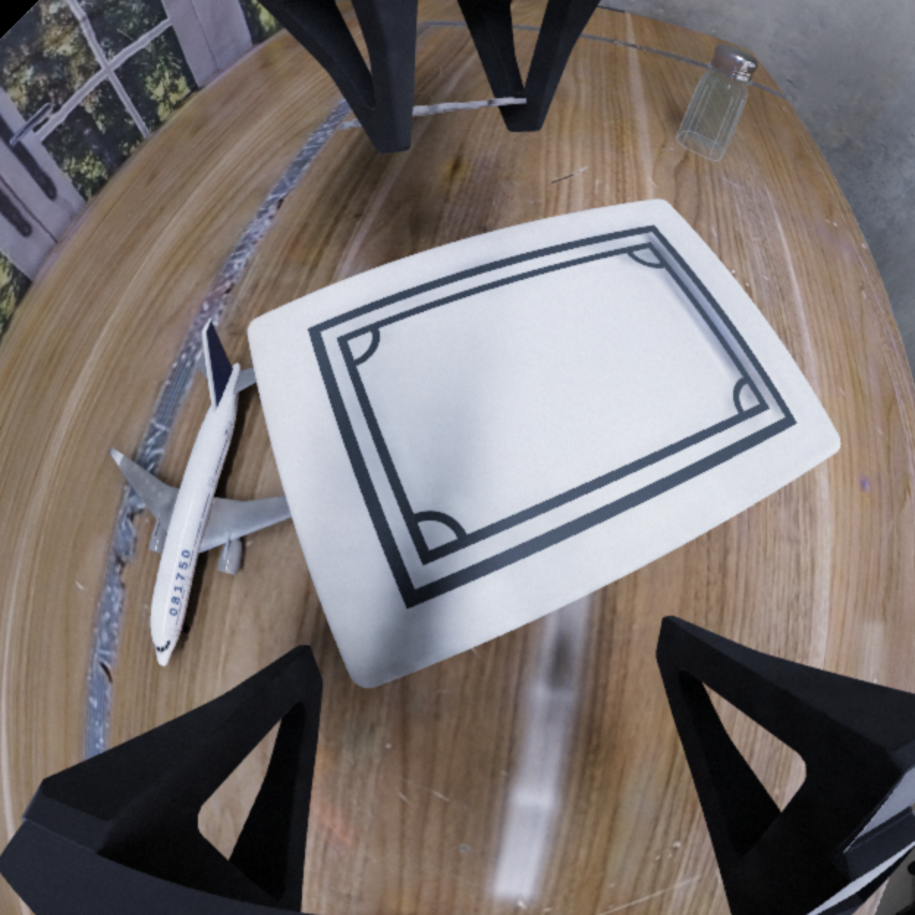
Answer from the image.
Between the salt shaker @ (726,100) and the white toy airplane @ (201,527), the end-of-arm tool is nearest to the white toy airplane.
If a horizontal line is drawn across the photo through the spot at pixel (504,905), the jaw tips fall above it.
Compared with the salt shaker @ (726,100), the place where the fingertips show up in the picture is lower.
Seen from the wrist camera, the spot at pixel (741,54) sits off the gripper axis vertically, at 30 centimeters up.
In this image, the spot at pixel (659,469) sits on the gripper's right.
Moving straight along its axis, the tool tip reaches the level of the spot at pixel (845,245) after 22 centimeters.
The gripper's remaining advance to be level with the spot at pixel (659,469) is 2 centimeters.
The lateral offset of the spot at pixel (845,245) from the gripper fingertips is 31 centimeters to the right.
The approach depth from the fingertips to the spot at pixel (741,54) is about 20 centimeters.
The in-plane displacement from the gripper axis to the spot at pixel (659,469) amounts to 5 centimeters to the right and 4 centimeters up.
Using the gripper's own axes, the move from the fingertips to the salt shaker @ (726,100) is 19 centimeters to the right, 27 centimeters up and 22 centimeters forward.
